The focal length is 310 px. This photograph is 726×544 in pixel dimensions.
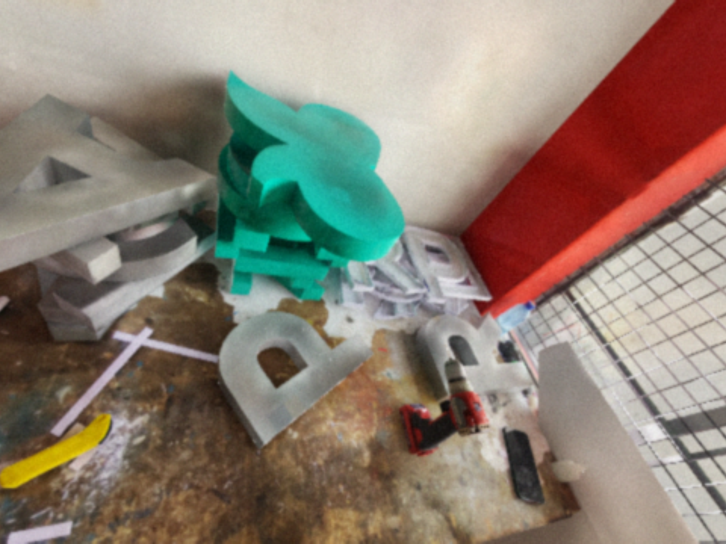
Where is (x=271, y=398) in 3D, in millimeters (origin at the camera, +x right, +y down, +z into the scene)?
(-189, 256, 611)

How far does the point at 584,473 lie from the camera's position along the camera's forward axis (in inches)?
33.52

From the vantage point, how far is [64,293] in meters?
0.47

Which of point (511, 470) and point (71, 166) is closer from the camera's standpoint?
point (71, 166)

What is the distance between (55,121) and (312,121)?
45.8 cm

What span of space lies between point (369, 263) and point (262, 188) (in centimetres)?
50.8

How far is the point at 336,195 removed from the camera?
53.3cm

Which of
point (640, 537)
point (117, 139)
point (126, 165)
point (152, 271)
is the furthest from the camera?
point (640, 537)

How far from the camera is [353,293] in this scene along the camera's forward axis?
929 millimetres

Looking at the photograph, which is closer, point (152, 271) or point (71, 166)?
point (71, 166)

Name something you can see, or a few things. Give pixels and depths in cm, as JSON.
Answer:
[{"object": "red power drill", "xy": [419, 432], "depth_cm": 70.8}, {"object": "green lobed slab", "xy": [351, 197], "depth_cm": 55.0}, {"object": "silver metal letter", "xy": [271, 330], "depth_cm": 70.3}, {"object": "green letter", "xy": [236, 200], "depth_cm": 58.0}]

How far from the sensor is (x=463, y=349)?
98.1 centimetres

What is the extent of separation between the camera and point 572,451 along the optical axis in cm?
88.0

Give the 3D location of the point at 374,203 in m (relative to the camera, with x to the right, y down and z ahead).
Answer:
(0.016, -0.126, 0.569)

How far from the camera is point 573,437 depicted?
887mm

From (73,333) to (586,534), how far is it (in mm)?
1258

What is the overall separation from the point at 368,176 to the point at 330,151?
9.1 cm

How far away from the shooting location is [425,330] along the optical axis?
3.018ft
